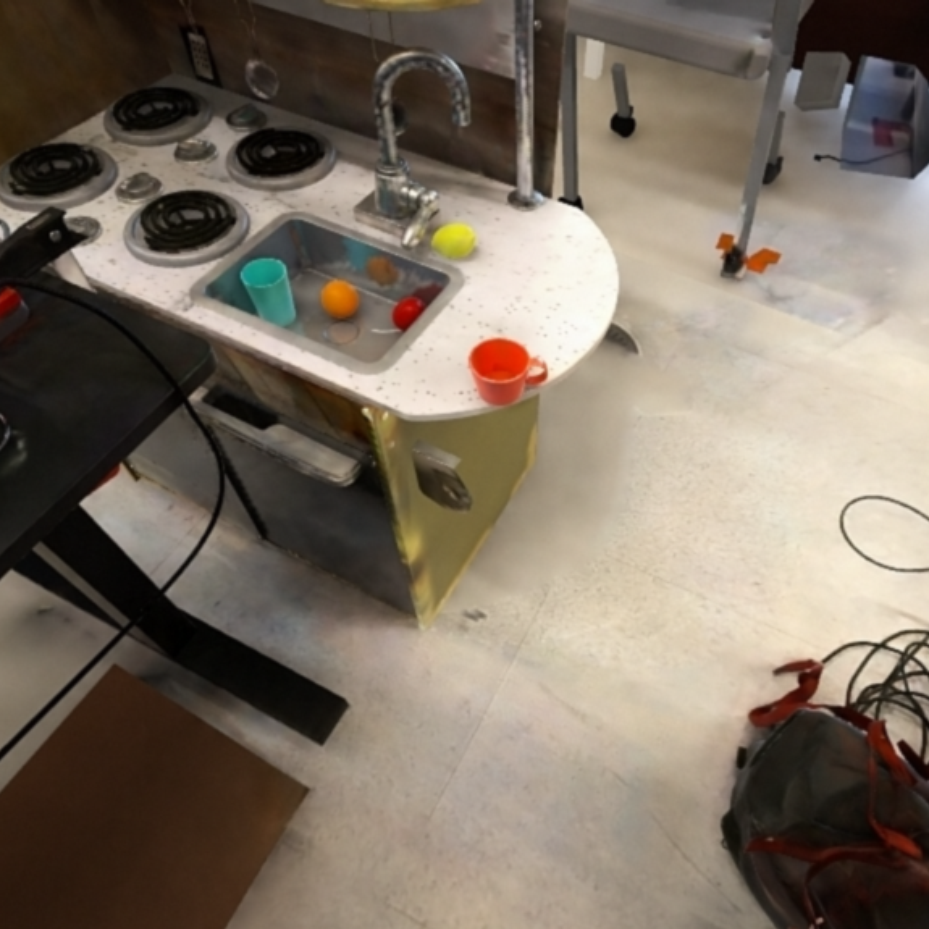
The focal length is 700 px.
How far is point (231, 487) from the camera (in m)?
1.040
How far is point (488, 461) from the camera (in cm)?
107.3
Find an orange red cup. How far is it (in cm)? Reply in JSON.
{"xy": [504, 357], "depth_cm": 68.8}
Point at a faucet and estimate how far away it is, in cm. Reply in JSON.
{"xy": [449, 68], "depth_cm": 70.0}
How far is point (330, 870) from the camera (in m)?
0.925
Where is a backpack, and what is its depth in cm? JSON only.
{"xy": [811, 842], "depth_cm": 71.0}
